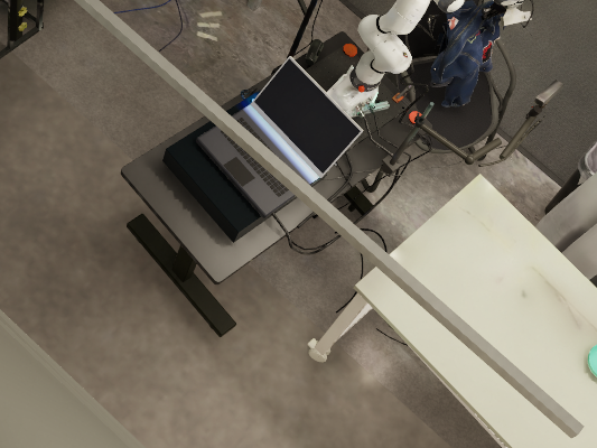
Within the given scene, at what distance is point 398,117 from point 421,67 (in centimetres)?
60.3

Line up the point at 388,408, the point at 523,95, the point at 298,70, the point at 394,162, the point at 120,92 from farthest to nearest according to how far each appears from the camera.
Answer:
1. the point at 523,95
2. the point at 120,92
3. the point at 388,408
4. the point at 394,162
5. the point at 298,70

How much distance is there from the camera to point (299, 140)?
13.037 ft

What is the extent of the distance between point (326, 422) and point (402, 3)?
1.79 meters

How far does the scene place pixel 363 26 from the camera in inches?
156.69

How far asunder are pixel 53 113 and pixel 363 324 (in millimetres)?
1701

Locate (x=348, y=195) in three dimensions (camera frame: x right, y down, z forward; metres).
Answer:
(0.233, -0.132, 4.881)

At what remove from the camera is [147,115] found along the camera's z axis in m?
4.91

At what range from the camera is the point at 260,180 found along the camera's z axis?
3.90 metres

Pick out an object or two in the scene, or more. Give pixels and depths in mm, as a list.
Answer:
- jean jacket (451, 66): 4474 mm

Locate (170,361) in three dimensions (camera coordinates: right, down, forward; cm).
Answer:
(-53.6, 57.5, 441.1)

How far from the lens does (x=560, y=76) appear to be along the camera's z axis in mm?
5679

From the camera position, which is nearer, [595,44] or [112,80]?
[112,80]

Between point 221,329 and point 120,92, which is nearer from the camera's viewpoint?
point 221,329

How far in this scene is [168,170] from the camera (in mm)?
3961

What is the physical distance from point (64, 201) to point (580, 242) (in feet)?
7.37

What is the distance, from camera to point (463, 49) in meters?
4.41

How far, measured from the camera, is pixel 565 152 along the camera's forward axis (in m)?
5.45
